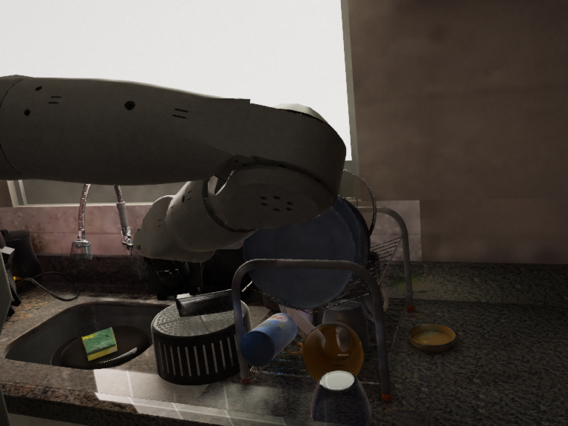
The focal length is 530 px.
Out of the surface at (513, 237) and the blue cylindrical container at (261, 350), closest to the camera is the blue cylindrical container at (261, 350).
The distance from the camera to the flexible faucet spout at (83, 248) is 129 centimetres.
The estimated depth of the steel sink at (152, 305) from the camera is 144 centimetres.
Seen from the camera, the wire dish rack at (237, 317) lies at a depth of 97 centimetres.
The surface at (335, 258) lies at roughly 97 centimetres from the camera.
From the steel sink at (152, 305) to the surface at (501, 59) it is 105 centimetres.
Looking through the camera, the surface at (525, 355) is about 101 centimetres away.
Of the two, the surface at (501, 59) and the surface at (379, 407), the farther is the surface at (501, 59).
